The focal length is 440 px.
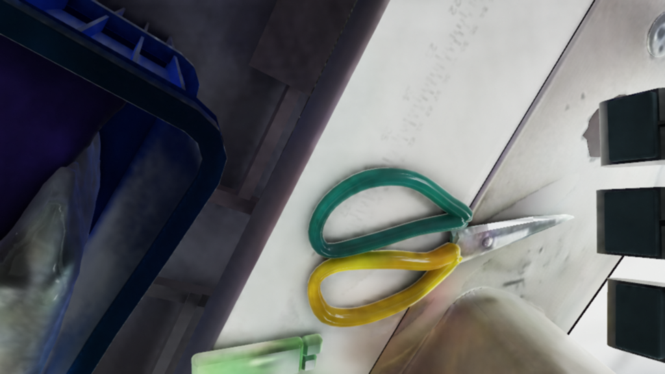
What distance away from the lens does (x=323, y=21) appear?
0.907 metres

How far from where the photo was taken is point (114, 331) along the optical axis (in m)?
0.388

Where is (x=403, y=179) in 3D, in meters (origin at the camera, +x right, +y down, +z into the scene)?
(0.041, -0.004, 0.257)

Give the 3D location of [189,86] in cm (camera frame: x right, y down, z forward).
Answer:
(-20.1, -14.1, 62.2)

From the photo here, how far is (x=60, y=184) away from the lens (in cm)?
39.8

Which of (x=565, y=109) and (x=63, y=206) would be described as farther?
(x=63, y=206)

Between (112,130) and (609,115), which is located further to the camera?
(112,130)

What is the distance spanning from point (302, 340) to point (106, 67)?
0.748ft

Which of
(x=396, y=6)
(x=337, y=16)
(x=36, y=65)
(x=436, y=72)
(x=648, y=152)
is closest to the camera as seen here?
(x=648, y=152)

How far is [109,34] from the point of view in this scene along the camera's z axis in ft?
2.719

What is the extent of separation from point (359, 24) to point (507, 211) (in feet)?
0.543

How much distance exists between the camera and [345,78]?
23.5 centimetres

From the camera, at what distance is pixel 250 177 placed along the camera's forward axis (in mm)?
998

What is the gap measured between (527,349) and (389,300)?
92mm

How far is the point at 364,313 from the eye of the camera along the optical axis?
289 mm

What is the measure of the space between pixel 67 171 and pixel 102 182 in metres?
0.231

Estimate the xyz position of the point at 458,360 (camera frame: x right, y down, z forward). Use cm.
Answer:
(8.7, 12.0, 30.6)

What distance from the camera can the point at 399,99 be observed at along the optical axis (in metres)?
0.248

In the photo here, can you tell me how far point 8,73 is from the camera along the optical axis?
0.352 m

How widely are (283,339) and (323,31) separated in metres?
0.758

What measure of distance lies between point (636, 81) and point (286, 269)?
268mm

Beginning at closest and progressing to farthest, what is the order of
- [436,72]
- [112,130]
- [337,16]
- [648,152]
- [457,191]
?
[648,152] → [436,72] → [457,191] → [112,130] → [337,16]

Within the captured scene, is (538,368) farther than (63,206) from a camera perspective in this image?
No
